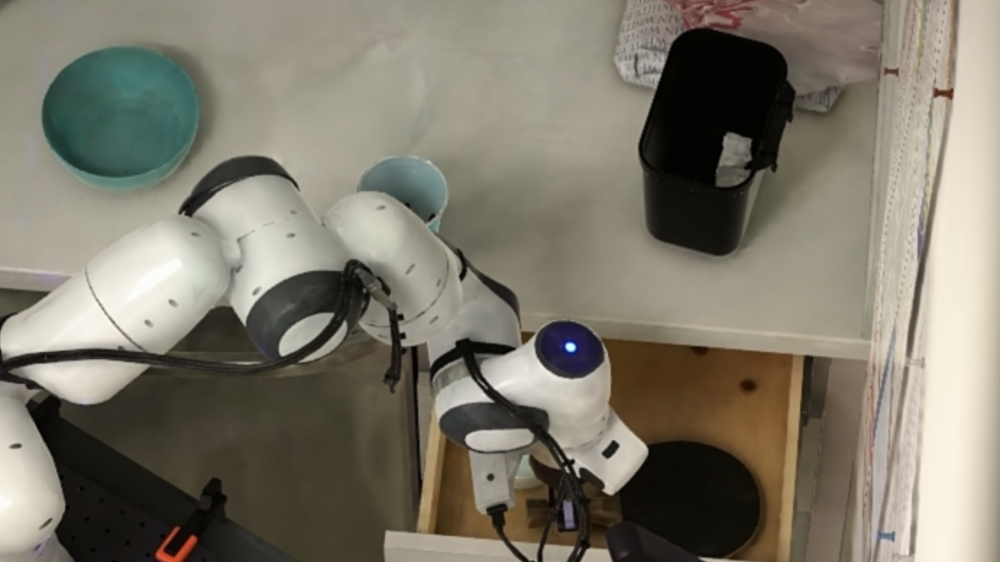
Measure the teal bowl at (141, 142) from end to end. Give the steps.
True size ~ 16.8 cm
Opposite edges: (42, 119), (198, 119)
Size in pixels = 198 - 42 = 156 px
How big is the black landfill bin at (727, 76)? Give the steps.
True size ~ 23.1 cm
Opposite edges: (678, 245), (745, 37)
Size in pixels = sqrt((745 - 678)**2 + (245 - 37)**2) = 219 px
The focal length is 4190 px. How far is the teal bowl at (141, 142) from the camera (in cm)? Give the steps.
Distance from the camera = focal length * true size / size in pixels = 4190 * 16.8 / 156 = 451.2 cm
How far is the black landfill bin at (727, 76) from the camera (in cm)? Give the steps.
Distance from the camera = focal length * true size / size in pixels = 4190 * 23.1 / 219 = 442.0 cm
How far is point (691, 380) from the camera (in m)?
4.59
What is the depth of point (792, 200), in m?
4.51
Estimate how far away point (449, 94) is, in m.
4.58
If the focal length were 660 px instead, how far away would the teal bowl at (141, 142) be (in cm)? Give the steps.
Distance from the camera = focal length * true size / size in pixels = 660 * 16.8 / 156 = 71.1 cm
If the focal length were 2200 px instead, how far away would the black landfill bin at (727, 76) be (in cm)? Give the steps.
Distance from the camera = focal length * true size / size in pixels = 2200 * 23.1 / 219 = 232.1 cm
